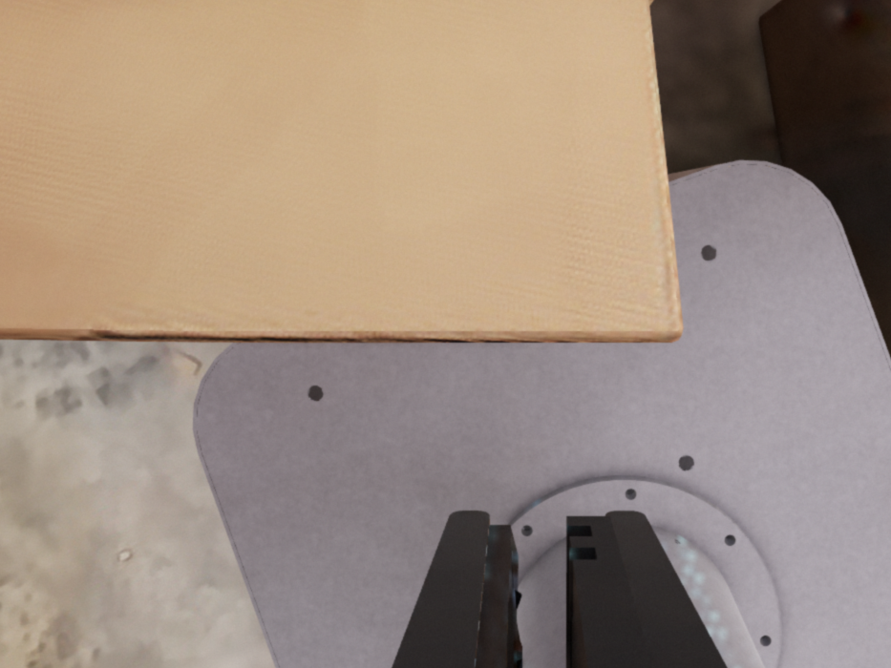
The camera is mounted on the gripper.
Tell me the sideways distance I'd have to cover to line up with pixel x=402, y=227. 1.7 cm left
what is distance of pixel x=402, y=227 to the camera 9.0 cm
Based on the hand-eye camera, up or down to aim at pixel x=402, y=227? up
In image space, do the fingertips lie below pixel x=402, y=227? yes
